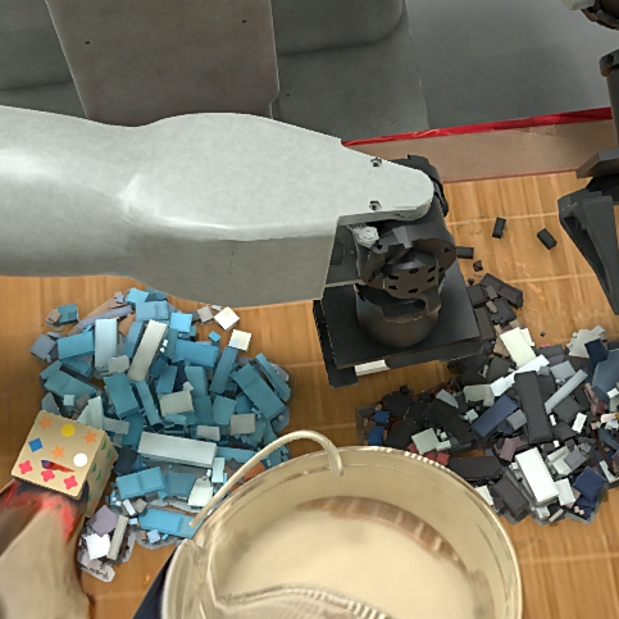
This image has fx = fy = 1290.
The estimated distance from the patterned beige cube seen at (73, 447) to the surface at (117, 22) is 0.368 m.
Looking through the camera, the patterned beige cube seen at (73, 447) is about 0.960 m away.
In camera coordinates, the surface at (464, 412) has a depth of 1.001 m.
Comparing the surface at (163, 435) with the surface at (48, 253), the object at greater depth is the surface at (163, 435).
The estimated depth of the surface at (105, 381) from the camera is 1.013 m.
From the lens, the surface at (141, 32) is about 1.101 m away.
